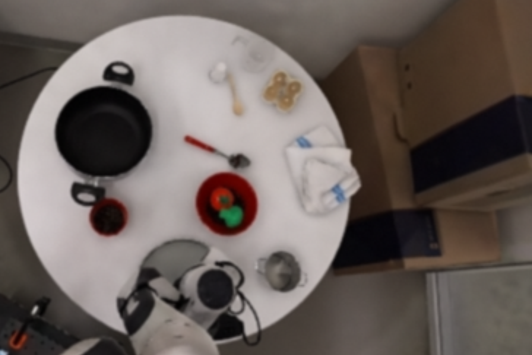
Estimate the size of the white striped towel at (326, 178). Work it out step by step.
Physical span ≈ 21.6 cm
Edge pixels: (310, 131), (335, 205)
Span in the image = √((335 - 310)² + (205 - 131)²) = 78 px
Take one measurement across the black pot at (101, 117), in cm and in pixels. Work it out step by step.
Physical span ≈ 25.4 cm
Edge pixels: (70, 97), (135, 170)
Span in the image = √((135 - 70)² + (170 - 97)²) = 98 px
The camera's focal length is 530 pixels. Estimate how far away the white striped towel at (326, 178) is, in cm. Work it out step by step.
Depth = focal length · physical span / span in the image = 530 · 21.6 / 78 = 146.8 cm
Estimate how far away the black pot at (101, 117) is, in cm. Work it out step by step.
Depth = focal length · physical span / span in the image = 530 · 25.4 / 98 = 137.4 cm
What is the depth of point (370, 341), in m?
2.066
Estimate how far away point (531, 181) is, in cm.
134.0
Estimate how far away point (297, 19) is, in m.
1.874
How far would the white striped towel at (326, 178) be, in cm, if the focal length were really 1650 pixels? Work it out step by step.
Depth = focal length · physical span / span in the image = 1650 · 21.6 / 78 = 456.9 cm
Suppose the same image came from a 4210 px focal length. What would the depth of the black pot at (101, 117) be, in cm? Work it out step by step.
Depth = focal length · physical span / span in the image = 4210 · 25.4 / 98 = 1091.2 cm
